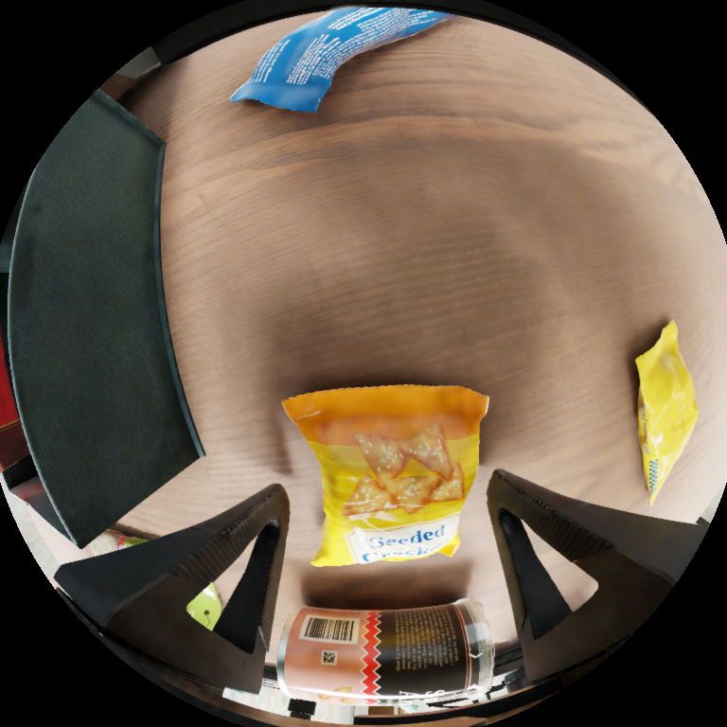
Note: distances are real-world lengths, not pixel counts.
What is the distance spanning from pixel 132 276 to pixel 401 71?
166 millimetres

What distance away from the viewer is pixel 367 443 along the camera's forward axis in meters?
0.076

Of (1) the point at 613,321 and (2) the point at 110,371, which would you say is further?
(1) the point at 613,321

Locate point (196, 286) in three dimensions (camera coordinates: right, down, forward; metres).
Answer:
(-0.071, -0.033, 0.094)

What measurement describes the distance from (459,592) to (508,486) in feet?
0.352

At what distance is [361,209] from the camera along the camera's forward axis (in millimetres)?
88

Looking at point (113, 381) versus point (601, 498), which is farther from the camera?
point (601, 498)

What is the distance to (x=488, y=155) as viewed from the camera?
0.082 metres

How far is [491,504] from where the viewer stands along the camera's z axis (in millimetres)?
79

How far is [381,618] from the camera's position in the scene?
0.298 ft

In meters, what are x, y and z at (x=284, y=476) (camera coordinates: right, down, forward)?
(-0.034, 0.048, 0.101)

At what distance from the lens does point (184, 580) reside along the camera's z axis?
30mm

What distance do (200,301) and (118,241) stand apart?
4.9 centimetres

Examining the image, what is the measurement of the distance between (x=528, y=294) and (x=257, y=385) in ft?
0.374

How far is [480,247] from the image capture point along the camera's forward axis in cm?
8.7

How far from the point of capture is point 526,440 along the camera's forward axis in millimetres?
95
